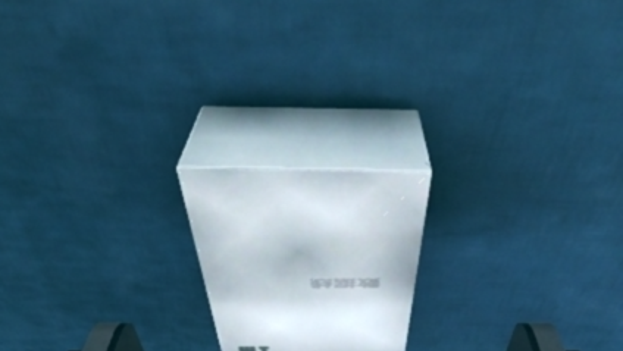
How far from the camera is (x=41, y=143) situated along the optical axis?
139 millimetres

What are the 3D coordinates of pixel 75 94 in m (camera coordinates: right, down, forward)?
(-0.059, -0.020, 0.129)

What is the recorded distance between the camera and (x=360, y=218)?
115 millimetres

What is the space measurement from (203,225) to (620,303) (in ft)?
0.480

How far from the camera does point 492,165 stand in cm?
13.7

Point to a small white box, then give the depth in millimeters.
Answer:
(340, 247), 122 millimeters

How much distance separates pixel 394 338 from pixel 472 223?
1.61 inches

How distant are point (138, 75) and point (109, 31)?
12mm

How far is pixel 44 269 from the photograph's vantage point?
0.172m

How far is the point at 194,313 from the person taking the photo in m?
0.185

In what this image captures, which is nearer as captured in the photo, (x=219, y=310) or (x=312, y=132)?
(x=312, y=132)

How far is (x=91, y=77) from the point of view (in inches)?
4.94

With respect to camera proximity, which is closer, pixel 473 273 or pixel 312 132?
pixel 312 132

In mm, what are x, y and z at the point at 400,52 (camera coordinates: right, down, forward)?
(21, -29, 117)

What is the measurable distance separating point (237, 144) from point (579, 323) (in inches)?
5.70

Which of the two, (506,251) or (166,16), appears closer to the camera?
(166,16)

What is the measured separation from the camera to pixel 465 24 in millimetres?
112

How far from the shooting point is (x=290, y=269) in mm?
128
